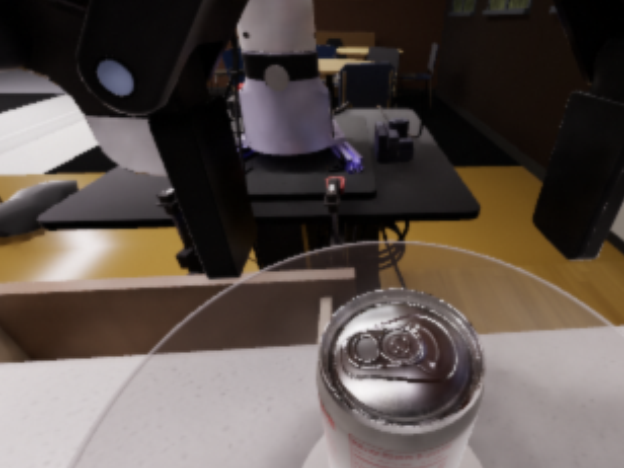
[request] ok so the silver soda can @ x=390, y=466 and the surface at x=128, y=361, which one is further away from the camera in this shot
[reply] The surface at x=128, y=361.
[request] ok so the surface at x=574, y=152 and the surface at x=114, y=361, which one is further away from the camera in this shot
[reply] The surface at x=114, y=361.
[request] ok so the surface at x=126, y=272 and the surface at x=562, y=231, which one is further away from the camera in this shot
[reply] The surface at x=126, y=272.
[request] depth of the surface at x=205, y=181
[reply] 0.068 m.
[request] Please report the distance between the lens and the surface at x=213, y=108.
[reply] 0.073 m.
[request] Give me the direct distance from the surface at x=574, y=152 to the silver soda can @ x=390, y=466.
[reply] 0.099 m.
